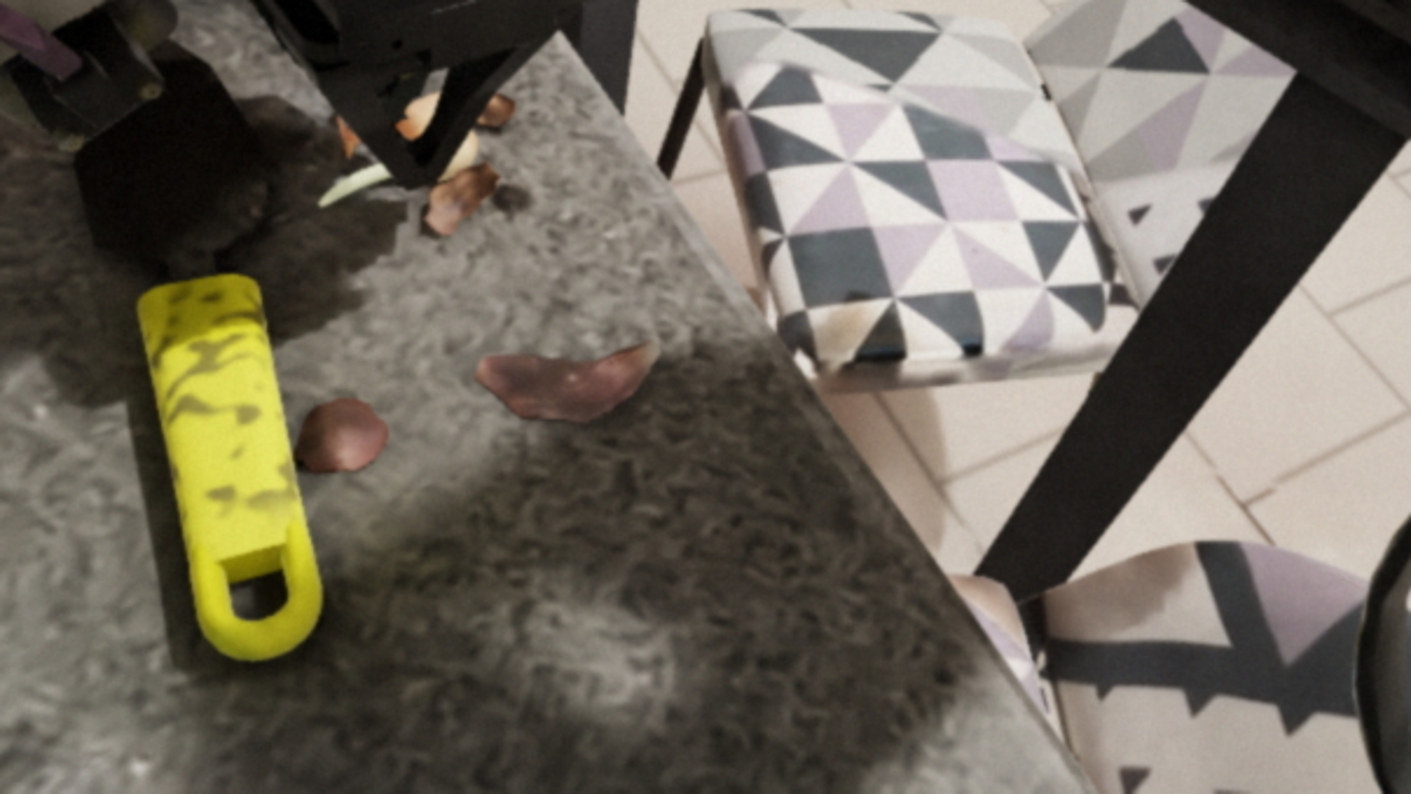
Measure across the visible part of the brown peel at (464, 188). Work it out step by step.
Actual size ≈ 2.5 cm
Edge pixels: (429, 224), (488, 165)
Apparent size = √((488 − 429)² + (224 − 165)²) = 83 px
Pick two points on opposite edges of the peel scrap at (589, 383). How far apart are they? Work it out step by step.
Actual size ≈ 4.1 cm
Edge pixels: (491, 392), (645, 379)
Apparent size = √((645 − 491)² + (392 − 379)²) = 155 px
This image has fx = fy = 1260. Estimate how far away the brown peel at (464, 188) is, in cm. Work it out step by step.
Distance from the camera = focal length × actual size / apparent size = 1260 × 2.5 / 83 = 38.0 cm
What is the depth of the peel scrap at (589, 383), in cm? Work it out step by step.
Distance from the camera = focal length × actual size / apparent size = 1260 × 4.1 / 155 = 33.3 cm
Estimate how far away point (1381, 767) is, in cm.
12.1
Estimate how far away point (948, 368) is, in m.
0.828
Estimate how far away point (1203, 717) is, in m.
0.608
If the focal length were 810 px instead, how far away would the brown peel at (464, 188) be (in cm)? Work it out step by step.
Distance from the camera = focal length × actual size / apparent size = 810 × 2.5 / 83 = 24.4 cm
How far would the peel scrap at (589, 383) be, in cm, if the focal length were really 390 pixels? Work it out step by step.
Distance from the camera = focal length × actual size / apparent size = 390 × 4.1 / 155 = 10.3 cm
